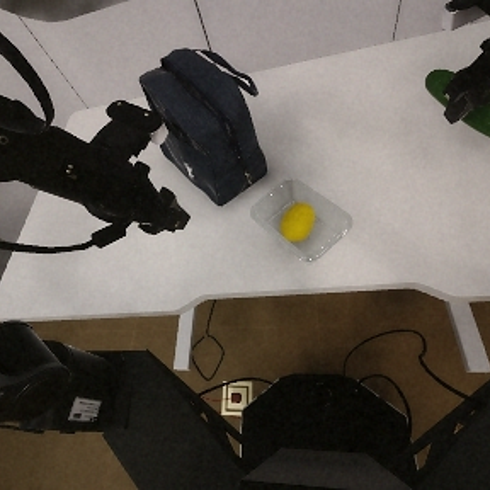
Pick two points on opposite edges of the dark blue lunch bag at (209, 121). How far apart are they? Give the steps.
Physical span ≈ 26.1 cm
Opposite edges: (186, 47), (234, 199)
Apparent span = √((234 - 186)² + (199 - 47)²) = 159 px
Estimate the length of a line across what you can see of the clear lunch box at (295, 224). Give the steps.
Physical span ≈ 10.2 cm
Opposite edges: (280, 243), (321, 194)
Apparent span = √((321 - 280)² + (243 - 194)²) = 64 px
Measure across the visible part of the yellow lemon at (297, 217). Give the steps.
Physical span ≈ 6.1 cm
Opposite edges: (297, 202), (297, 241)
Apparent span = 241 - 202 = 39 px
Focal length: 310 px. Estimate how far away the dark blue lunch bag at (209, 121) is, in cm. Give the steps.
Distance from the camera = focal length × physical span / apparent span = 310 × 26.1 / 159 = 50.9 cm
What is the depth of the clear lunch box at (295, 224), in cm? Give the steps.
Distance from the camera = focal length × physical span / apparent span = 310 × 10.2 / 64 = 49.4 cm
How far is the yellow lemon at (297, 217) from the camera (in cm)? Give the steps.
Distance from the camera = focal length × physical span / apparent span = 310 × 6.1 / 39 = 48.5 cm
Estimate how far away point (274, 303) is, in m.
1.23
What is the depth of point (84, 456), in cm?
112.4
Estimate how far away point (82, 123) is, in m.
0.84
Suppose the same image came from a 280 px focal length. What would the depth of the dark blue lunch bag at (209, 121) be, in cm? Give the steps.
Distance from the camera = focal length × physical span / apparent span = 280 × 26.1 / 159 = 46.0 cm
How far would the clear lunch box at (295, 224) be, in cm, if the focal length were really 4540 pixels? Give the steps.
Distance from the camera = focal length × physical span / apparent span = 4540 × 10.2 / 64 = 723.6 cm
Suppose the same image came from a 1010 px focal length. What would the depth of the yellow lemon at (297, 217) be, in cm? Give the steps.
Distance from the camera = focal length × physical span / apparent span = 1010 × 6.1 / 39 = 158.0 cm
